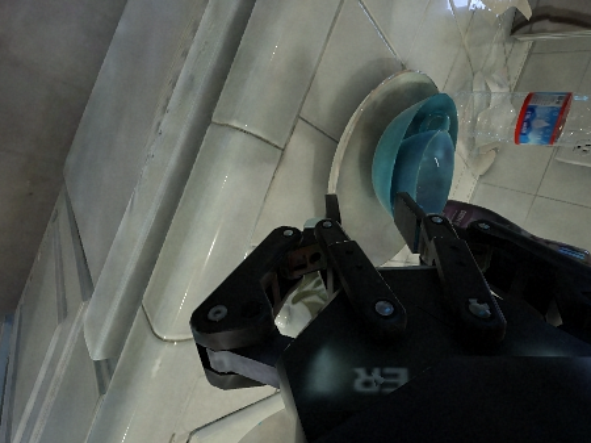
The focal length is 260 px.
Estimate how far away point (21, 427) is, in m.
0.39
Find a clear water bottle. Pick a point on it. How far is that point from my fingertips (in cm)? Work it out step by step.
Where the fingertips would meet: at (364, 206), depth ≈ 17.1 cm
Clear water bottle: at (578, 112), depth ≈ 28.5 cm
Forward = object depth - fingertip depth = 28.5 - 17.1 = 11.4 cm
Right of the fingertips ≈ 25.2 cm
Down from the fingertips ≈ -9.6 cm
Total distance = √(forward² + right² + down²) = √(11.4² + 25.2² + (-9.6)²) = 29.3 cm
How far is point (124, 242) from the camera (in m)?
0.24
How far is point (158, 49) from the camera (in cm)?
39.5
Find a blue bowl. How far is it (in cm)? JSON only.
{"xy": [415, 118], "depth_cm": 30.4}
